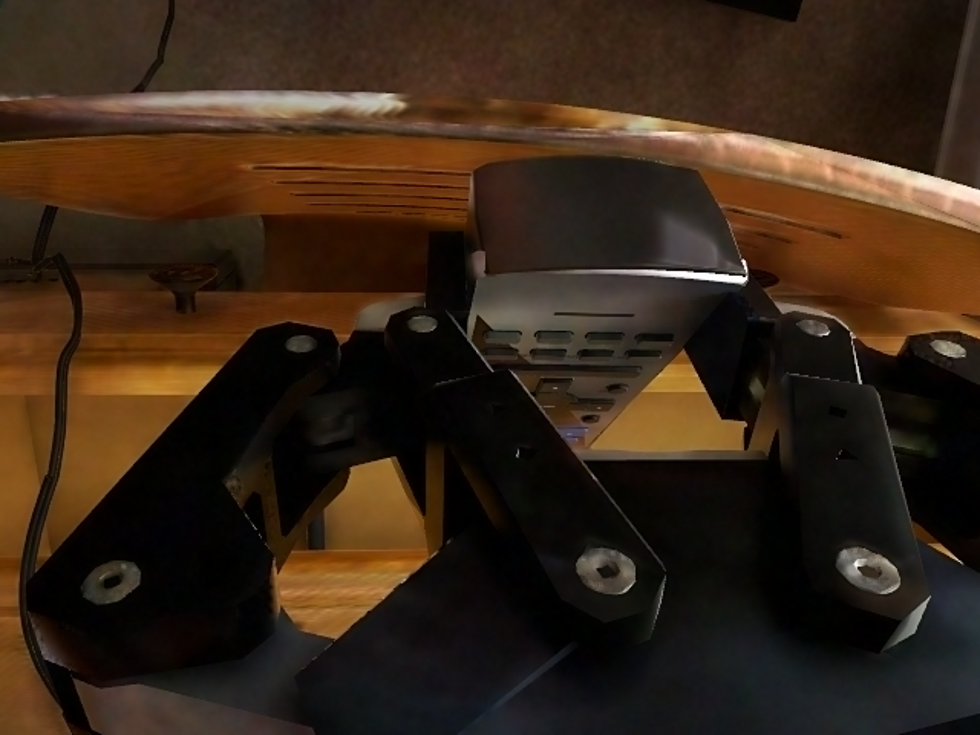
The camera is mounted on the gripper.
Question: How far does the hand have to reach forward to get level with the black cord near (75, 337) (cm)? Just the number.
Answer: 11

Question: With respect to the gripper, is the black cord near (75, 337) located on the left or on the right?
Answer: left

